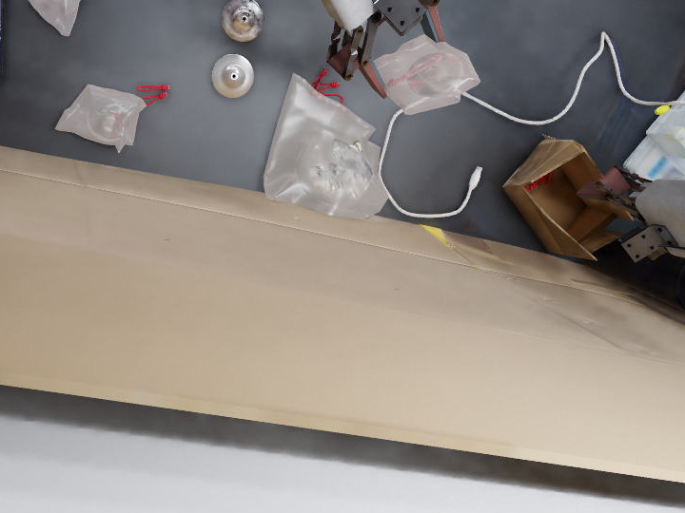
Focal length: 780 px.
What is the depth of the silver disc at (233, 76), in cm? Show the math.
Physical size ≈ 5.2 cm
Opposite edges: (233, 54), (233, 97)
Size in pixels = 97 - 54 = 43 px
Depth = focal length × physical size / size in pixels = 780 × 5.2 / 43 = 94.3 cm
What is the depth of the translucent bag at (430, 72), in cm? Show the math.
Physical size ≈ 8.1 cm
Opposite edges: (387, 94), (467, 55)
Size in pixels = √((467 - 387)² + (94 - 55)²) = 89 px
Depth = focal length × physical size / size in pixels = 780 × 8.1 / 89 = 71.0 cm
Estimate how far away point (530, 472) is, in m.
0.501
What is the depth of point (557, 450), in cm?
39.5
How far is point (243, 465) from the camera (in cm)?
41.6
